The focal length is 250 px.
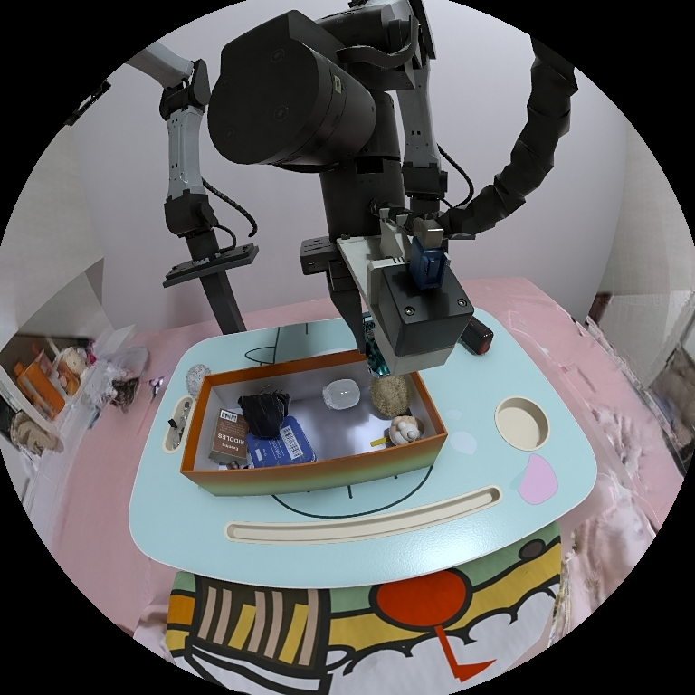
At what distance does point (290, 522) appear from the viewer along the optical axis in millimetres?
195

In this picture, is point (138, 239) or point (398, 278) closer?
point (398, 278)

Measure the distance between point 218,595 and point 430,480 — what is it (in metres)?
0.240

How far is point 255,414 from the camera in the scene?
219mm

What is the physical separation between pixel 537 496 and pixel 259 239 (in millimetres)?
941

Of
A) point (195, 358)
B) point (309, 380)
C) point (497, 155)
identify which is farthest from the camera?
point (497, 155)

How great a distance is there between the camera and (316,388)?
304 mm

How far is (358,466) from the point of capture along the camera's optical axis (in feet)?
0.635

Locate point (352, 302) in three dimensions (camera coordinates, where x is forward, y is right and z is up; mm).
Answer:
(167, 3, 30)

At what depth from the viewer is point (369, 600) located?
12.4cm

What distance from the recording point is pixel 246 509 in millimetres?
204

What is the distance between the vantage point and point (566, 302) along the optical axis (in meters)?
1.141

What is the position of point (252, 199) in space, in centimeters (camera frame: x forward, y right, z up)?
(67.4, -31.2, 48.3)

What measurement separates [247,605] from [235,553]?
0.059 meters

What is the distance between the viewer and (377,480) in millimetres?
225

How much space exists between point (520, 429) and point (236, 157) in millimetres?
376

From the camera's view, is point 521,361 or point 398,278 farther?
point 521,361

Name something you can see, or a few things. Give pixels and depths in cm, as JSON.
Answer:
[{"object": "brown fur pom pom", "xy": [395, 387], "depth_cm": 25.6}]
